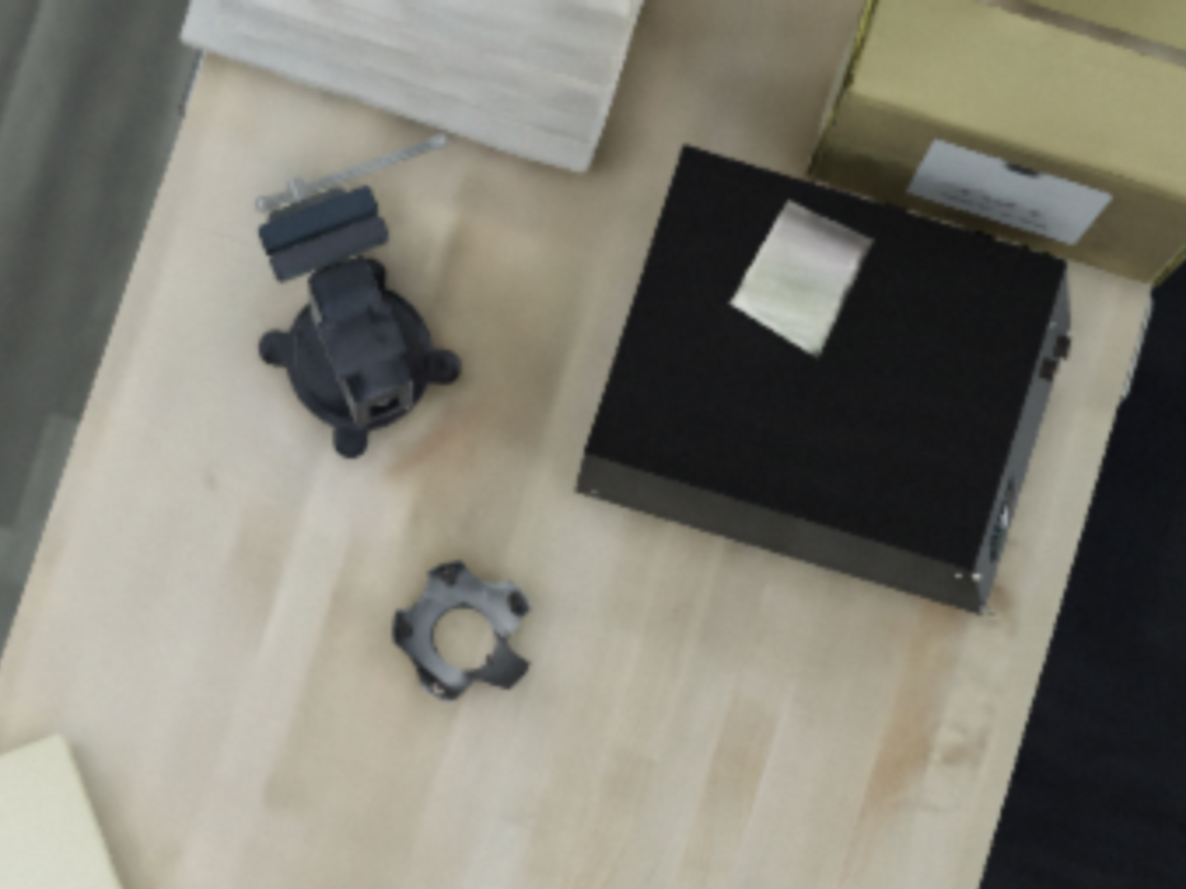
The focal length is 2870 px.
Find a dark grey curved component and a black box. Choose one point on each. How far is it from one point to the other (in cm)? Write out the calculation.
Dark grey curved component: at (505, 610), depth ≈ 232.5 cm
Black box: at (844, 421), depth ≈ 221.4 cm
Difference across the image ≈ 29.9 cm
Depth difference = 232.5 − 221.4 = 11.1 cm
Straight-line distance = √(difference across the image² + depth difference²) = √(29.9² + 11.1²) = 31.9 cm
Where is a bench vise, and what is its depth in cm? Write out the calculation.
Pixel: (365, 327)
Edges: (348, 168), (366, 451)
Span in the image = √((366 − 348)² + (451 − 168)²) = 284 px
Actual span ≈ 22.8 cm
Distance from the camera = focal length × actual span / span in the image = 2870 × 22.8 / 284 = 230.4 cm
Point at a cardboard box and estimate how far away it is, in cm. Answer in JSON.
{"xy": [1058, 141], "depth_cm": 215.5}
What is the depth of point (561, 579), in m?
2.342
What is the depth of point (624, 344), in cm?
221.5
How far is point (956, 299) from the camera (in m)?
2.230
